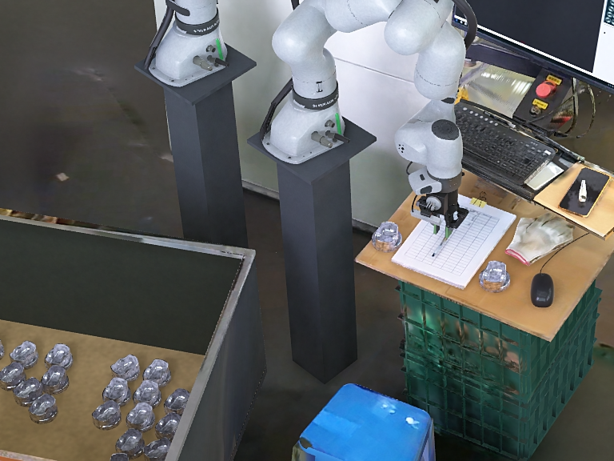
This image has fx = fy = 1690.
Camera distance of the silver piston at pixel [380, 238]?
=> 4.46 metres
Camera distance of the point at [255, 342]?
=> 4.59 metres
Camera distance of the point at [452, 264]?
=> 4.38 metres
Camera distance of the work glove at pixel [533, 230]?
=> 4.42 metres
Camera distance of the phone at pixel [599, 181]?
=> 4.31 metres
